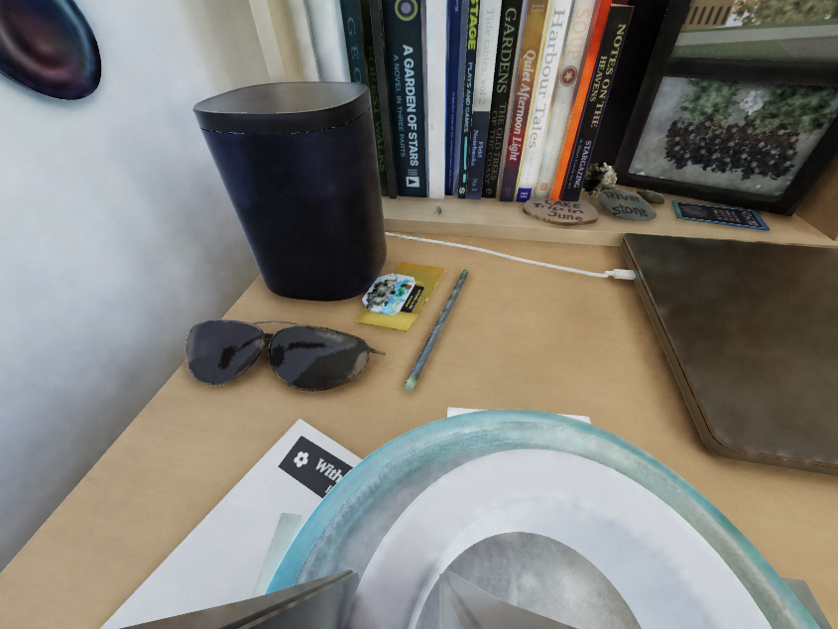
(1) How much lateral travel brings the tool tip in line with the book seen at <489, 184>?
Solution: 83 millimetres to the right
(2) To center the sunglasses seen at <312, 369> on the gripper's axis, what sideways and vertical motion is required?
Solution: 79 millimetres to the left, 12 millimetres down
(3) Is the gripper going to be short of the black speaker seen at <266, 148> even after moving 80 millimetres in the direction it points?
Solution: Yep
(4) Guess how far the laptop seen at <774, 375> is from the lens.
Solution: 234 millimetres
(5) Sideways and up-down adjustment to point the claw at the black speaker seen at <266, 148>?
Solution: 105 millimetres to the left, 143 millimetres up
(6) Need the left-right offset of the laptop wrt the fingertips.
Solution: 242 millimetres to the right
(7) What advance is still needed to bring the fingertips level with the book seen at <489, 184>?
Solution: 396 millimetres
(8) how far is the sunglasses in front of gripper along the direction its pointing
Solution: 176 millimetres
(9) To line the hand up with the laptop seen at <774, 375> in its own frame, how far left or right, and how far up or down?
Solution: 242 millimetres to the right, 11 millimetres down
